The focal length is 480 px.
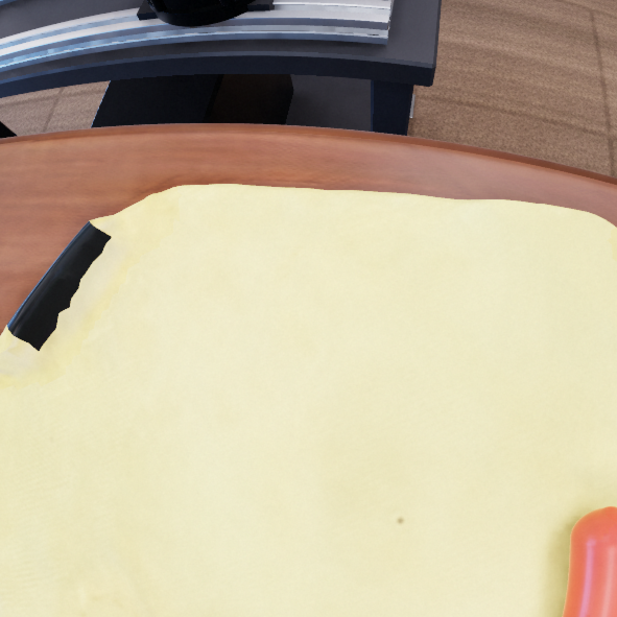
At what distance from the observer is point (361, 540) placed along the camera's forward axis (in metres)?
0.132

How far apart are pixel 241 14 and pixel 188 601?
0.951 ft

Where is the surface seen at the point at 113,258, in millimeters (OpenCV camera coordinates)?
(-69, -19, 159)

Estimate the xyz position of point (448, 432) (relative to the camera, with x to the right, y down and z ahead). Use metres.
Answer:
(0.042, 0.037, 0.136)

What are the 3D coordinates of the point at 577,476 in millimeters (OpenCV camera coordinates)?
(85, 52, 127)

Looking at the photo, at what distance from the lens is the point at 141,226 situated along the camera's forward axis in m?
0.161

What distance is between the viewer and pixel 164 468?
145 mm

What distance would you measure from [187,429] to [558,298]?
0.128 meters

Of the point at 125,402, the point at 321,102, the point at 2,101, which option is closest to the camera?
the point at 125,402

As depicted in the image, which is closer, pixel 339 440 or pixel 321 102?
pixel 339 440

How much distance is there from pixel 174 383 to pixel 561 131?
1147 mm

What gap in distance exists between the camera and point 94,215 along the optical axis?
0.562 ft

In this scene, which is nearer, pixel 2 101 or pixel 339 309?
pixel 339 309

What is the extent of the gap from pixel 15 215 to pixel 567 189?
0.723ft

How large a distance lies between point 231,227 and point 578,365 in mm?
124

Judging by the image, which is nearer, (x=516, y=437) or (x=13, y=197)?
(x=516, y=437)

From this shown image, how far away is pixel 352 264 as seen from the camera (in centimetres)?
15.1

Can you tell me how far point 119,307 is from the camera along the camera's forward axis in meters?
0.159

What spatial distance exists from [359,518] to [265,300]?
7.4 cm

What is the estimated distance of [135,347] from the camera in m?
0.154

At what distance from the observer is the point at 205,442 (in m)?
0.145

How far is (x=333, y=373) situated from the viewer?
0.144 meters

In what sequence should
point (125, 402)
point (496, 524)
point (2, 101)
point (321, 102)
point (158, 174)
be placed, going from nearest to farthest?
point (496, 524)
point (125, 402)
point (158, 174)
point (321, 102)
point (2, 101)
